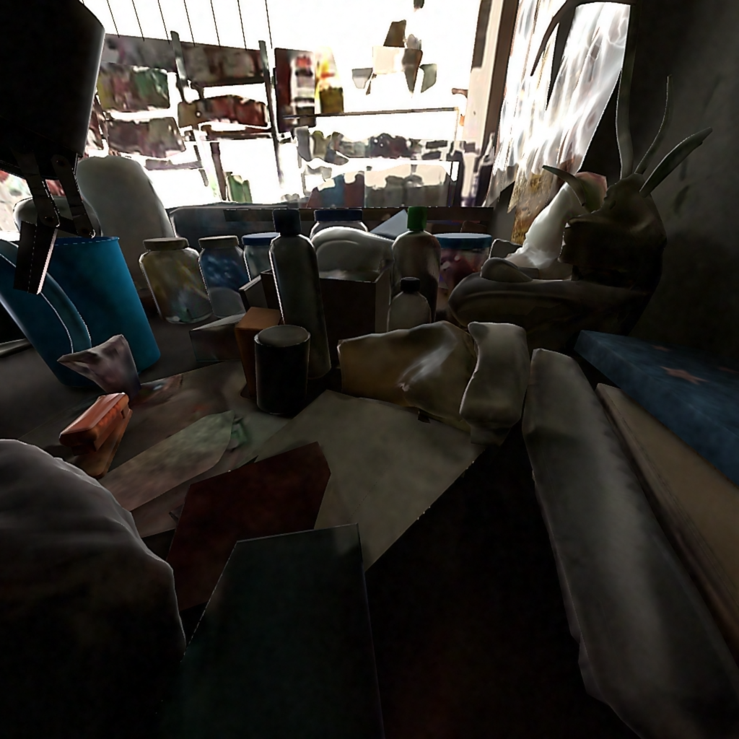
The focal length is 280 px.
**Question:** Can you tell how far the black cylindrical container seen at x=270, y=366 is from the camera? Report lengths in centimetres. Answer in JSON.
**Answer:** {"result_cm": 28.0}

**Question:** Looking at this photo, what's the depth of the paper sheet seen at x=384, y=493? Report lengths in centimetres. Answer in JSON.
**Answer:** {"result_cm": 19.0}

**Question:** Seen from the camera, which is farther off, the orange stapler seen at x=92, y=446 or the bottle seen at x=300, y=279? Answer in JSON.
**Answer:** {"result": "bottle"}

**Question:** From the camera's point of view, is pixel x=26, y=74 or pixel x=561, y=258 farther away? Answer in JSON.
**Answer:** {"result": "pixel x=561, y=258"}

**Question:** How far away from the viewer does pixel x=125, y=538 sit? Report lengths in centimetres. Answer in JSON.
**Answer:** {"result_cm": 9.5}

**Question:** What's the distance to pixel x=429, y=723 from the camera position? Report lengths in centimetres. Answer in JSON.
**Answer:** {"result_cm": 12.7}

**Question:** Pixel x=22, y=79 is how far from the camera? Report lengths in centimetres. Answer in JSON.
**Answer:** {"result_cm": 18.9}

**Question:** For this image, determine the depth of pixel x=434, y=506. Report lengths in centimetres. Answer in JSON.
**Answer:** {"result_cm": 21.9}

